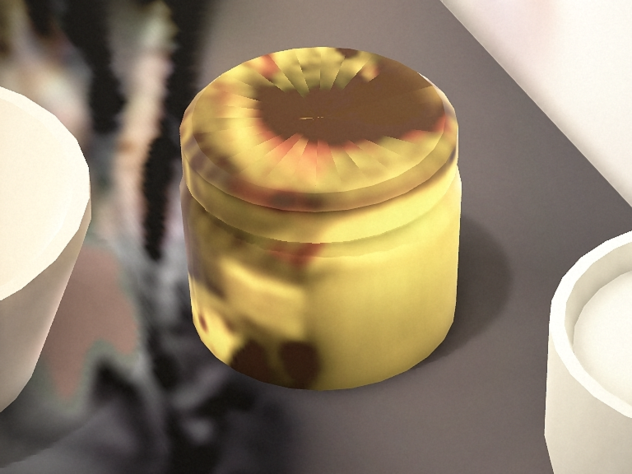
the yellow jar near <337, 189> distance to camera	56.7 centimetres.
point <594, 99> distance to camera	67.7 centimetres.
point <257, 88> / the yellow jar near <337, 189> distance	4.5 centimetres.
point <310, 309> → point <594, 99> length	13.3 centimetres.
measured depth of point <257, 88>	60.0 centimetres.
